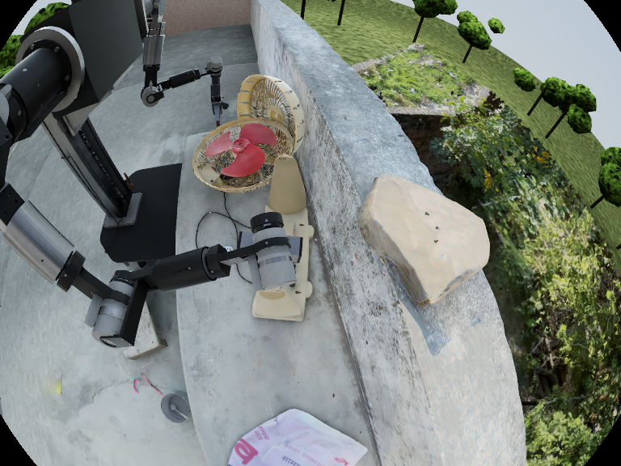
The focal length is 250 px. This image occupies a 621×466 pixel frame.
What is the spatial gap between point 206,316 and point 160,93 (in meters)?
0.89

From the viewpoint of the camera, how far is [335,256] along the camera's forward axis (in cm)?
74.1

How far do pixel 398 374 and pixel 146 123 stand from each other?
7.949ft

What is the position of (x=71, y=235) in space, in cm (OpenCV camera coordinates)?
(-161.6, 1.9, 111.9)

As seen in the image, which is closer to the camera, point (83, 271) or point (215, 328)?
point (83, 271)

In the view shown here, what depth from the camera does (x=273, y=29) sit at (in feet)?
4.03

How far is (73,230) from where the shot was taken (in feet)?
3.73

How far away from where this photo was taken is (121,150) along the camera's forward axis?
1527 mm

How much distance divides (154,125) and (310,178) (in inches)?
67.62

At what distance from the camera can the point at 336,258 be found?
0.74m

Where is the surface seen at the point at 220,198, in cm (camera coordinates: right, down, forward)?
(-35.9, -13.7, 93.6)

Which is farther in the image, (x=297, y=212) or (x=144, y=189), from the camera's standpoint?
(x=144, y=189)

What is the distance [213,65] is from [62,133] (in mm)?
716

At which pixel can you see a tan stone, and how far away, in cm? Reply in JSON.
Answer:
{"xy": [403, 222], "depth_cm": 44.0}

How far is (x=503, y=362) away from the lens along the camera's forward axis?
0.37m

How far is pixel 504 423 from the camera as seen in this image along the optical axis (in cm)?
29.8

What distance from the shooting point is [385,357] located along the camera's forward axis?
486mm

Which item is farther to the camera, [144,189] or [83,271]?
[144,189]
